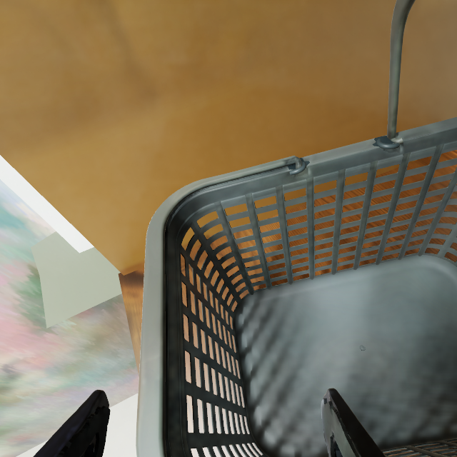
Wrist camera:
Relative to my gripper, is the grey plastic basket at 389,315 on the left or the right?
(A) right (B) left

(A) right

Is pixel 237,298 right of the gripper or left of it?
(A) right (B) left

(A) right

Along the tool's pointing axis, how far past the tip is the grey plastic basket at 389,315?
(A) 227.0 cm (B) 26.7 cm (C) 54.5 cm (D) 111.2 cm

(B) 26.7 cm

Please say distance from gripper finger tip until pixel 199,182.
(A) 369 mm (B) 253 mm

(B) 253 mm

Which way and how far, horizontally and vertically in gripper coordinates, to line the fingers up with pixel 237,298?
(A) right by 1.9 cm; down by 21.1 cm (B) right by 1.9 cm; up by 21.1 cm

(A) right by 1.9 cm; down by 21.1 cm

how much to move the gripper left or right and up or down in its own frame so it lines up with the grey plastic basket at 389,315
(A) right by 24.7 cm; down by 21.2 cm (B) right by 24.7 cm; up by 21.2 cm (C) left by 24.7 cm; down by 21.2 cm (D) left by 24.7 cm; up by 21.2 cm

(A) right by 24.7 cm; down by 21.2 cm

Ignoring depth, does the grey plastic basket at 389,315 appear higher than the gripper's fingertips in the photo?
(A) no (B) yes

(B) yes

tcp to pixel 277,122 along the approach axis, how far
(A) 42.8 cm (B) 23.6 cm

(A) 42.8 cm

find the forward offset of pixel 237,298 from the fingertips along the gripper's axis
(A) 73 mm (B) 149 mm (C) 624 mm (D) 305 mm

(D) 305 mm

